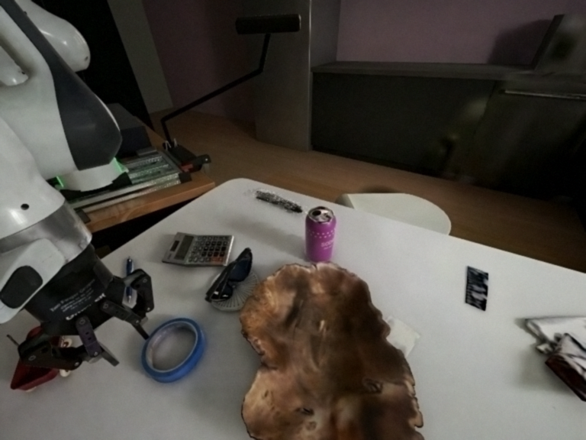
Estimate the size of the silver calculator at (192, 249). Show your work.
Real span ≈ 14.2 cm
Edge pixels: (168, 248), (230, 252)
Span in pixels = √((230 - 168)² + (252 - 248)²) = 62 px
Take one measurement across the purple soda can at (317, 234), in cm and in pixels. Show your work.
Real span ≈ 6.3 cm
Edge pixels: (305, 234), (334, 234)
Span in pixels = 334 - 305 = 29 px
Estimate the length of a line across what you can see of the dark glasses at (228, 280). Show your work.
Real span ≈ 13.0 cm
Edge pixels: (213, 301), (251, 252)
Span in pixels = √((251 - 213)² + (301 - 252)²) = 62 px
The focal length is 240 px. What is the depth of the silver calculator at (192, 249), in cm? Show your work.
Depth = focal length × real span / span in pixels = 240 × 14.2 / 62 = 55.0 cm
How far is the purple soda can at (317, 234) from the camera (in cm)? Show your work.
Depth = focal length × real span / span in pixels = 240 × 6.3 / 29 = 52.1 cm
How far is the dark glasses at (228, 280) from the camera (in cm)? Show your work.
Depth = focal length × real span / span in pixels = 240 × 13.0 / 62 = 50.3 cm
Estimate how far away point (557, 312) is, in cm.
45.6
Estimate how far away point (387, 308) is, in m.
0.470
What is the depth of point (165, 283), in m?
0.526
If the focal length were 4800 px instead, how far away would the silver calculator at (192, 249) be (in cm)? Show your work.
Depth = focal length × real span / span in pixels = 4800 × 14.2 / 62 = 1099.4 cm
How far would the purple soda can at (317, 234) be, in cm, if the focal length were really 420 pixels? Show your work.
Depth = focal length × real span / span in pixels = 420 × 6.3 / 29 = 91.2 cm
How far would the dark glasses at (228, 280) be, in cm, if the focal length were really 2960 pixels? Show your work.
Depth = focal length × real span / span in pixels = 2960 × 13.0 / 62 = 620.6 cm
